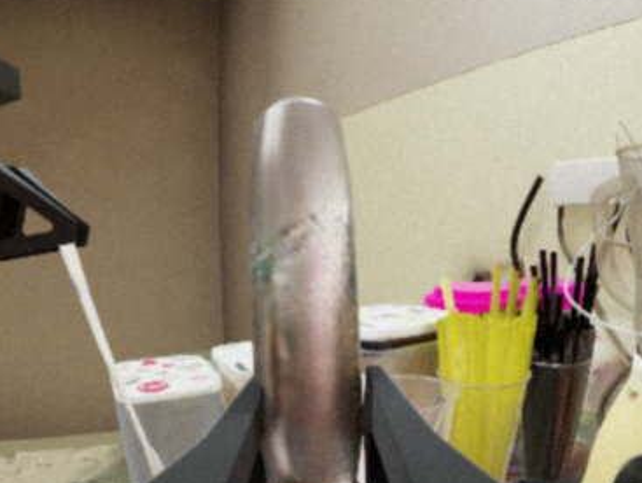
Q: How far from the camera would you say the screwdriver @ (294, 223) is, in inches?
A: Roughly 4.2 in from the viewpoint.
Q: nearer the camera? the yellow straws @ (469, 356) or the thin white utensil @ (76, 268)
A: It's the thin white utensil.
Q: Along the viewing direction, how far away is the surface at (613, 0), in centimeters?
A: It's roughly 71.0 cm from the lens.
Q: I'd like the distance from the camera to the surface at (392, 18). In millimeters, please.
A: 1336 mm or so.
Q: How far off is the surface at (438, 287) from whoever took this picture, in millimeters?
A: Somewhere near 601 mm.
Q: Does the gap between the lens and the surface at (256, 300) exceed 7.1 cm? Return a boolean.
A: true
